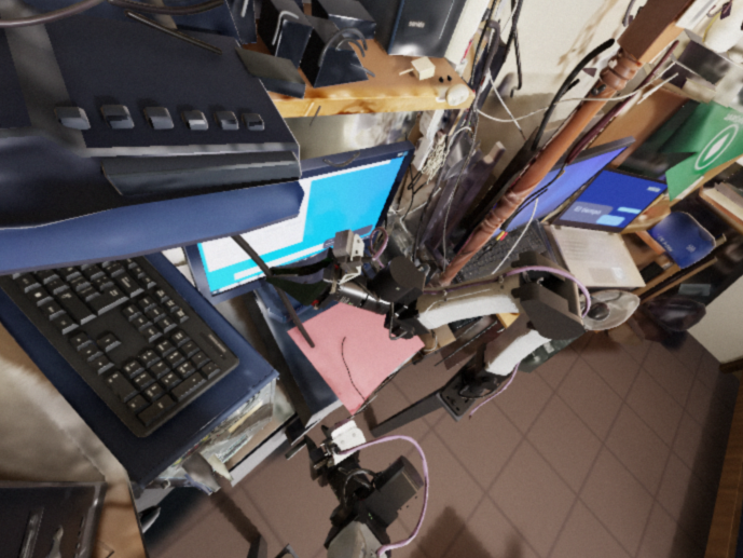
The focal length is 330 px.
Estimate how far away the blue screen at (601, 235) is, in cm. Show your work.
Actual size ≈ 45.0 cm
Endpoints: (590, 286), (616, 169)
Size in the image = √((616 - 590)² + (286 - 169)²) = 120 px
Distance = focal length · actual size / size in the image = 330 · 45.0 / 120 = 123.8 cm
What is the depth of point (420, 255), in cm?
123.1
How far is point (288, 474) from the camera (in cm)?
139.3
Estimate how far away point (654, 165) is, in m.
1.475
